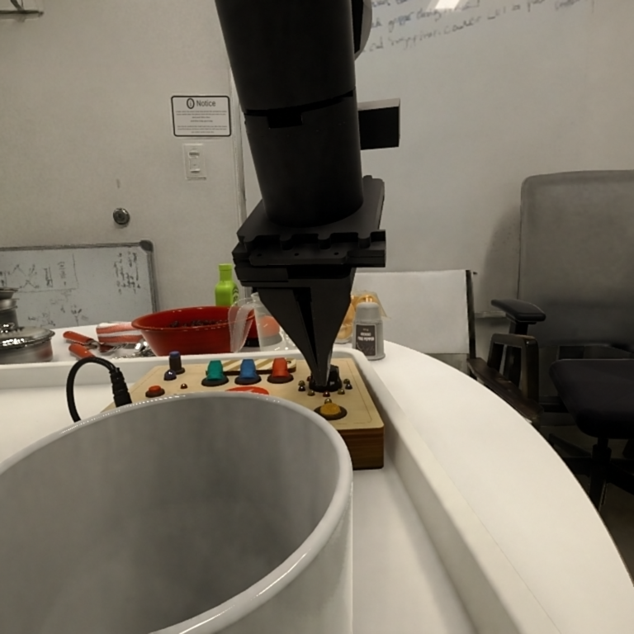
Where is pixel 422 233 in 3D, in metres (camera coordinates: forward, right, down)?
(1.409, 0.393, -0.313)

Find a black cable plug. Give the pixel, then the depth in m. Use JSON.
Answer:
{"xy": [123, 394], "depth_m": 0.243}

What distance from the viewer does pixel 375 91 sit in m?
1.312

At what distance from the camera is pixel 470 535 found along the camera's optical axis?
152 millimetres

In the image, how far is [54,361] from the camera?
1.694 ft

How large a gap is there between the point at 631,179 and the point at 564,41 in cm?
53.3

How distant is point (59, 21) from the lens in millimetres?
1254

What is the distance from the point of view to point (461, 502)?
0.563 ft

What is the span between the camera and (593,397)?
3.278 ft

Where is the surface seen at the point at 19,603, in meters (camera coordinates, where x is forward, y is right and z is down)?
(0.087, -0.069, 0.066)

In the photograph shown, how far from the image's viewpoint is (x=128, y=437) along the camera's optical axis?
4.50 inches

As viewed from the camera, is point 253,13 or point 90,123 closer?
point 253,13

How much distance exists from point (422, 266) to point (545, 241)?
1.330 ft

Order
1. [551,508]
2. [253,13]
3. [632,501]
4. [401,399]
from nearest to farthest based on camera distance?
[253,13] → [551,508] → [401,399] → [632,501]

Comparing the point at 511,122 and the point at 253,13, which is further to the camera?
the point at 511,122

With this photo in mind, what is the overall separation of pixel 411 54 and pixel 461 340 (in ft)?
3.293

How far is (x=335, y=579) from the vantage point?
6.8cm

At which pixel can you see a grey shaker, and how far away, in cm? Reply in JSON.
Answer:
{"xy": [371, 332], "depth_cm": 47.1}

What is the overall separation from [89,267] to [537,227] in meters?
1.589
